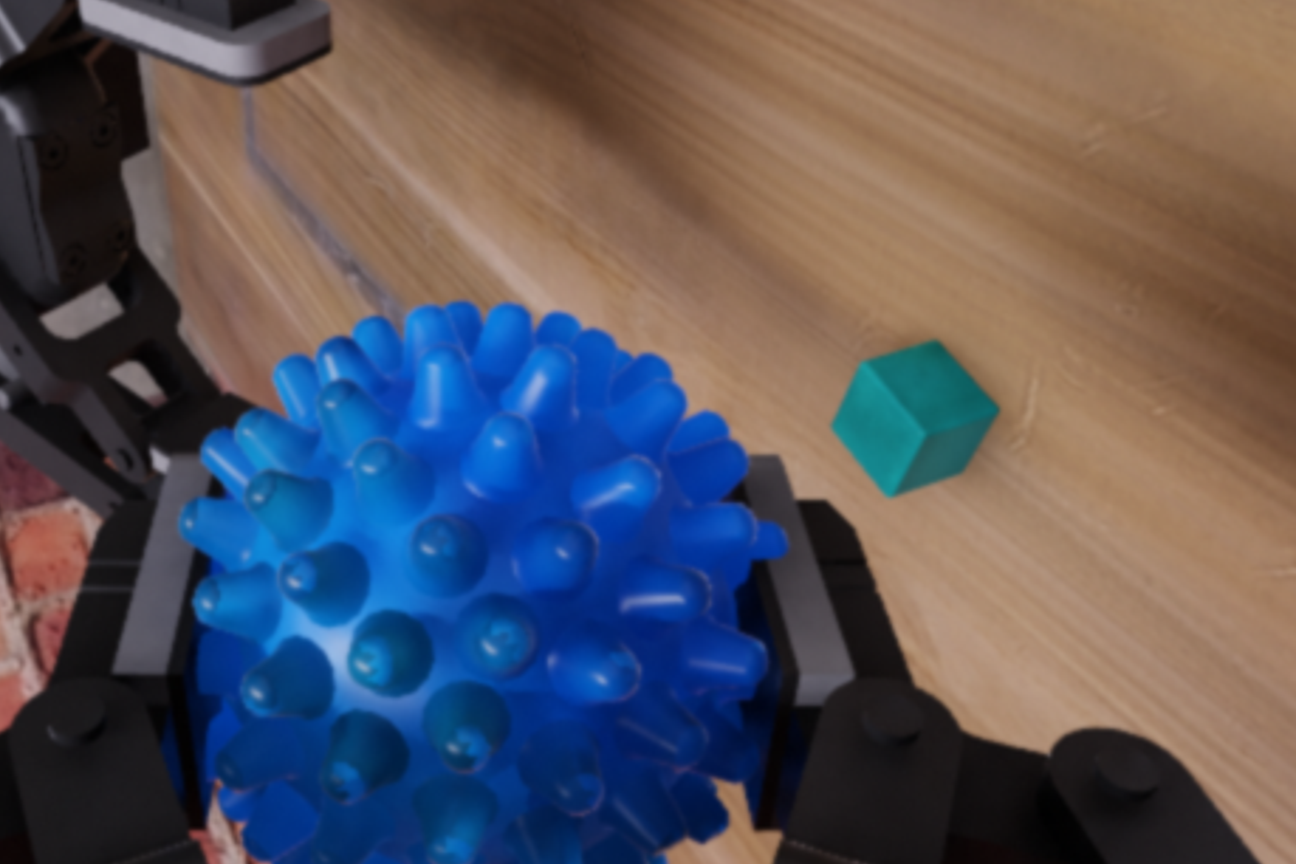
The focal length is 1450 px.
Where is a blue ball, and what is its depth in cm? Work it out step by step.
Position in the image: (554, 625)
Opposite edges: (197, 655), (733, 595)
Apparent span = √((733 − 197)² + (655 − 595)²) = 539 px
Real span ≈ 5.3 cm
Depth = focal length × real span / apparent span = 1450 × 5.3 / 539 = 14.3 cm
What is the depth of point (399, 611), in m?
0.130
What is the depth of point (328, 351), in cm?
14.4
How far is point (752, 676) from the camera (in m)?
0.135
